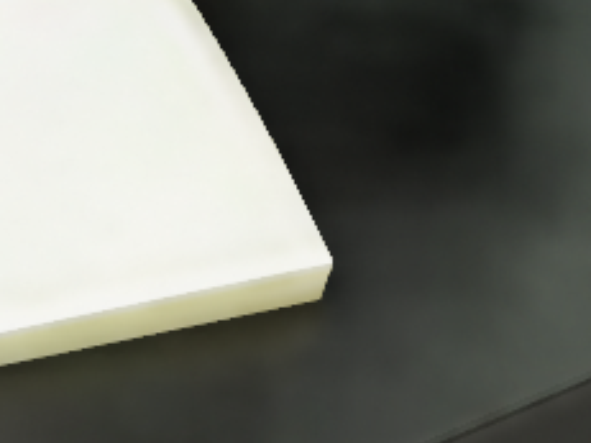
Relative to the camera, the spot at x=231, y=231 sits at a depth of 23 inches.
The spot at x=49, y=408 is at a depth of 22 inches.
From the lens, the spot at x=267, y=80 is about 24 inches away.
